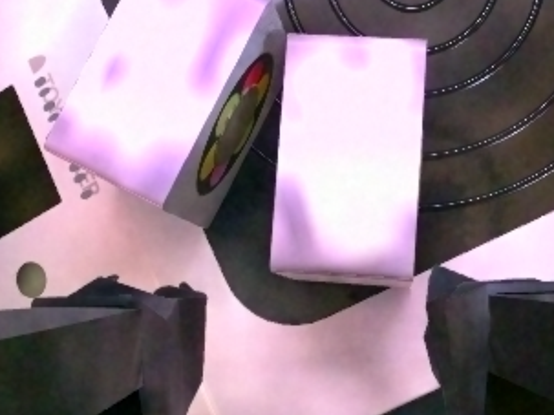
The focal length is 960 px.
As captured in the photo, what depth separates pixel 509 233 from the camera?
0.179 metres

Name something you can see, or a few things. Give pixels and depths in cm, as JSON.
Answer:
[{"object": "block", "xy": [375, 138], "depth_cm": 14.5}]

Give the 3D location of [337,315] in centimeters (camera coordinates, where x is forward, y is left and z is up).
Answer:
(18.1, -1.1, -2.0)

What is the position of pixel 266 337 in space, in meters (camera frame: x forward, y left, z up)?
(0.182, 0.002, -0.024)

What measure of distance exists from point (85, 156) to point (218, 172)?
0.094ft

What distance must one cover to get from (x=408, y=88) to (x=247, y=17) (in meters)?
0.028

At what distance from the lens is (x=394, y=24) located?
186mm

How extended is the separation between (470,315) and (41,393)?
0.056 metres

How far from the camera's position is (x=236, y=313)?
183 millimetres

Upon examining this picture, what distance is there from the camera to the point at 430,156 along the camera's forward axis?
182 millimetres

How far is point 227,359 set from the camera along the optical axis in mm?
183

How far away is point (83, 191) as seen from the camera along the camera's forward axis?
0.192 m

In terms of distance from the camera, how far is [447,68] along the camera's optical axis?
0.183 meters

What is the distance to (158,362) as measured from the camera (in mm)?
118

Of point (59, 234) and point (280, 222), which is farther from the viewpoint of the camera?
point (59, 234)

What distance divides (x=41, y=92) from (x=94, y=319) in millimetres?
110
